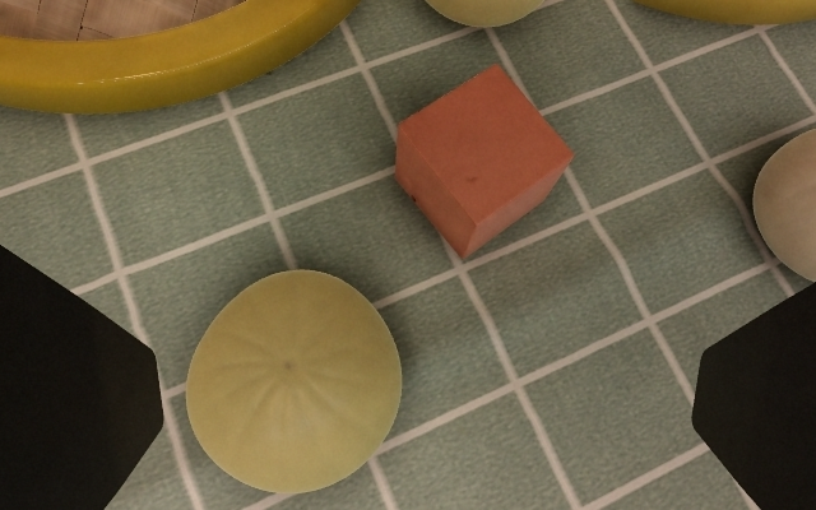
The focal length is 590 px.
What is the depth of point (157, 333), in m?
0.173
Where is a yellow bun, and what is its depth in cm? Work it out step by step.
Pixel: (286, 344)
Edge pixels: (216, 464), (373, 306)
Apparent size = √((373 - 216)² + (464 - 306)²) = 223 px
Actual size ≈ 5.3 cm
Depth = focal length · actual size / apparent size = 590 · 5.3 / 223 = 14.0 cm
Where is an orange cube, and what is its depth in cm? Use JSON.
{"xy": [471, 198], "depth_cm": 15.5}
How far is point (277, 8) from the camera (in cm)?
18.5
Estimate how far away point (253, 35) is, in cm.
18.3
